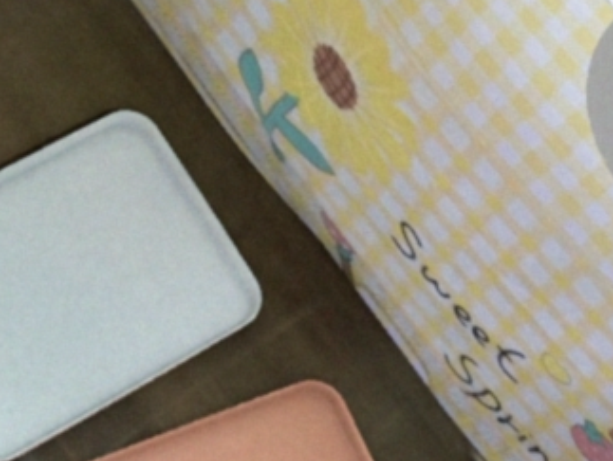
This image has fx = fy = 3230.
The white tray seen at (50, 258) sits 271 centimetres from the camera.
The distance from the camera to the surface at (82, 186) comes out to 275 centimetres.
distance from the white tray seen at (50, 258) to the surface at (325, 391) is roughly 26 centimetres
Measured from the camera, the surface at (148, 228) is 275 centimetres away.
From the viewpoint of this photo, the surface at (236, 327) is 273 centimetres away.
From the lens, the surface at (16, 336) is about 268 centimetres away.
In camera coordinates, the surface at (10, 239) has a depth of 271 centimetres.
